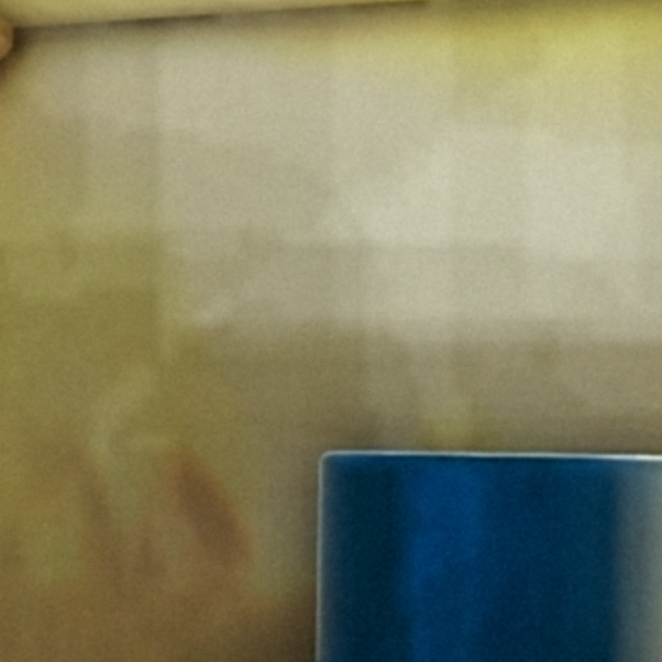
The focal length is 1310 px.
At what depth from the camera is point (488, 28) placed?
133 millimetres

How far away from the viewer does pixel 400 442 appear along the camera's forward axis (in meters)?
0.130

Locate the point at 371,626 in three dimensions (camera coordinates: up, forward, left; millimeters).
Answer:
(-21, 91, -3)

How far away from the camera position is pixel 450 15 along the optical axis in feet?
0.439

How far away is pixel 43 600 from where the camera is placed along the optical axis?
133 mm

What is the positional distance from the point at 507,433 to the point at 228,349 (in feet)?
0.097

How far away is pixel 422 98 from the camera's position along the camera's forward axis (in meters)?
0.133

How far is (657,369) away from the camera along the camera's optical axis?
0.128 m

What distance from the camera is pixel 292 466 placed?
5.17 inches

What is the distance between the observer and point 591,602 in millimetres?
87

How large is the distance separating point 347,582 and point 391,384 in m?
0.040

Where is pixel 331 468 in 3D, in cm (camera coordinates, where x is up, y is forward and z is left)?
(-1.0, 9.6, 0.0)

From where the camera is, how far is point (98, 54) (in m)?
0.138

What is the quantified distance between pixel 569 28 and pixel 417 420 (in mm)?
42

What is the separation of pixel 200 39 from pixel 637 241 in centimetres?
4.9

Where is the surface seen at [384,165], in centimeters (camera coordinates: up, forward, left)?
(1.7, 13.3, -0.5)

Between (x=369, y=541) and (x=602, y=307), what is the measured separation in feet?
0.158
